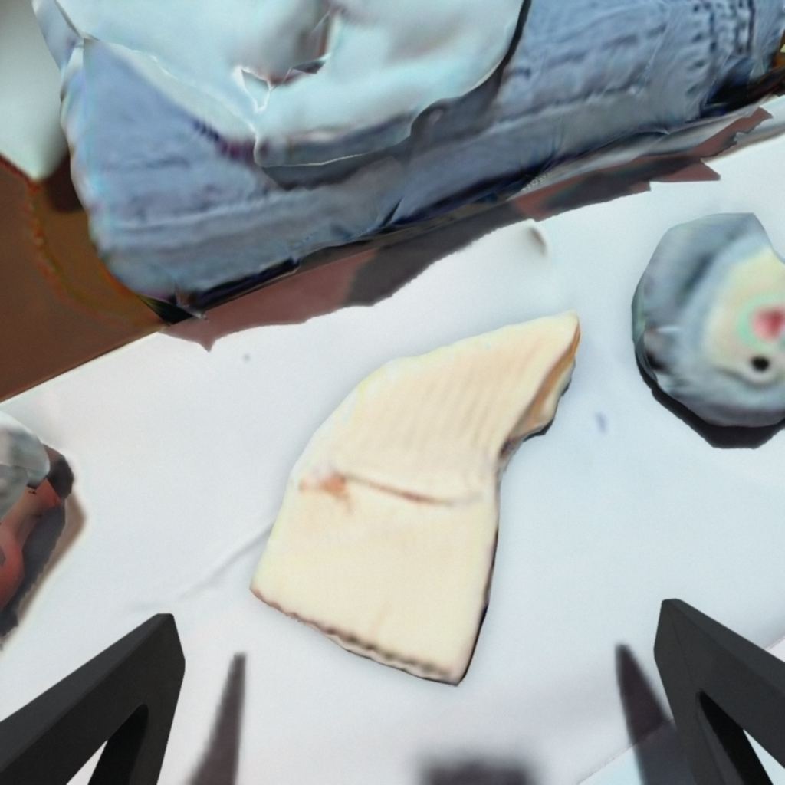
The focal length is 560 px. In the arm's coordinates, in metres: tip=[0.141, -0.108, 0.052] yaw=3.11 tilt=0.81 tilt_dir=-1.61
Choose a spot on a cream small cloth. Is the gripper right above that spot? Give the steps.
Cream small cloth: pixel (411, 555)
Spot straight below the gripper: (414, 632)
Gap right in the picture ≈ 0.000 m
Gap up in the picture ≈ 0.018 m
Picture right, in the arm's axes = (cos(yaw), sin(yaw)) = (cos(3.11), sin(3.11)) = (-1.000, 0.032)
Picture up, in the arm's axes = (-sin(yaw), cos(yaw)) = (-0.032, -1.000)
Move = gap right * picture right + gap up * picture up = 0.000 * (-1.000, 0.032) + 0.018 * (-0.032, -1.000) = (-0.001, -0.018) m
Target = tip + move = (0.141, -0.108) + (-0.001, -0.018) = (0.140, -0.126) m
Distance to move = sqrt((-0.001)^2 + (-0.018)^2) = 0.018 m
Lined up (within 0.02 m)? 0.018 < 0.02, so yes
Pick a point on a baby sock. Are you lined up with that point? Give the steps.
Baby sock: pixel (727, 277)
Spot straight below the gripper: (414, 632)
Gap right in the picture ≈ 0.083 m
Gap up in the picture ≈ 0.082 m
Picture right, in the arm's axes = (cos(yaw), sin(yaw)) = (cos(3.11), sin(3.11)) = (-1.000, 0.032)
Picture up, in the arm's axes = (-sin(yaw), cos(yaw)) = (-0.032, -1.000)
Move = gap right * picture right + gap up * picture up = 0.083 * (-1.000, 0.032) + 0.082 * (-0.032, -1.000) = (-0.086, -0.079) m
Target = tip + move = (0.141, -0.108) + (-0.086, -0.079) = (0.055, -0.187) m
Distance to move = sqrt((-0.086)^2 + (-0.079)^2) = 0.117 m
Lined up (within 0.02 m)? 0.117 >= 0.02, so no
